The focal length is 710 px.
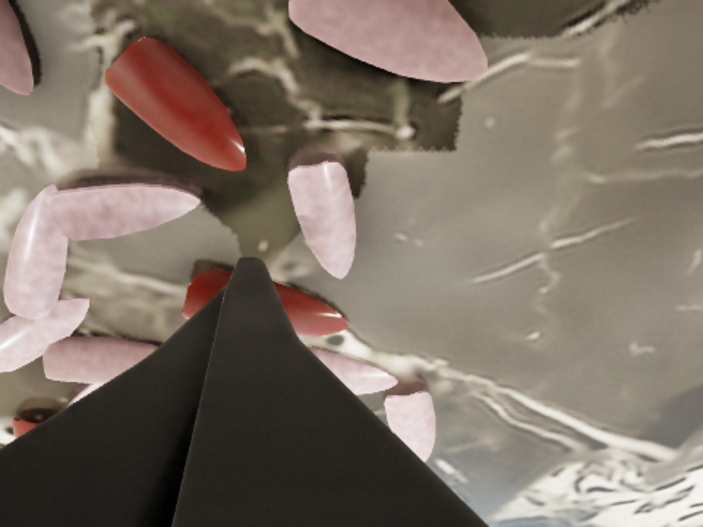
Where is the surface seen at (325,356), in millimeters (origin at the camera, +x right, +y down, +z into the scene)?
(-4, 16, 119)

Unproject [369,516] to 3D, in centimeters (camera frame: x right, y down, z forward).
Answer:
(0.1, 1.3, 3.8)

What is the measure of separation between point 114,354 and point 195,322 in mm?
45

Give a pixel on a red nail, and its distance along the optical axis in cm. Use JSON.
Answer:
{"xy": [205, 136], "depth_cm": 9.3}

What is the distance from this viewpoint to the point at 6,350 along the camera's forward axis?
0.113 m

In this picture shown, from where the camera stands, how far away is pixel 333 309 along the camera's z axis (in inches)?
4.47

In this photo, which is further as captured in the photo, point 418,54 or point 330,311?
point 330,311

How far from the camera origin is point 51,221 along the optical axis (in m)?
0.101

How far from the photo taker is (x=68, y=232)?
0.101 m

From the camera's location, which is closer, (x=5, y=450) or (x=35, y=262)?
(x=5, y=450)

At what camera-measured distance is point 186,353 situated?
68 millimetres

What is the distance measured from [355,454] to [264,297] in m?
0.036

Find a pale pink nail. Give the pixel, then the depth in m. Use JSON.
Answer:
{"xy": [314, 183], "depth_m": 0.097}

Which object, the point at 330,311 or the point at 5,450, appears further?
the point at 330,311

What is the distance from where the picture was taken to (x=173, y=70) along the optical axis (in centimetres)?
8.8

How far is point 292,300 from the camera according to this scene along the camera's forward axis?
111 mm

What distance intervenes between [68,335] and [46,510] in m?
0.078

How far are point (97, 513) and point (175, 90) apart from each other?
0.060 m

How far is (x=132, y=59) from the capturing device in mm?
86
